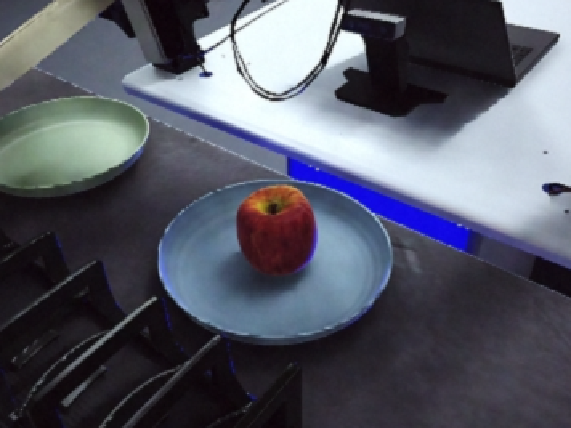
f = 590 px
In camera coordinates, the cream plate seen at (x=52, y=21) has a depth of 19.3 inches.
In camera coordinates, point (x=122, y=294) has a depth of 19.4 inches.
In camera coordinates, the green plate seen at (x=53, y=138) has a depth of 27.1 inches.
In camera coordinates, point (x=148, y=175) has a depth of 24.9 inches.
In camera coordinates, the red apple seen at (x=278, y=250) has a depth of 18.4 inches.
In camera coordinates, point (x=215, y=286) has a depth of 19.5 inches.
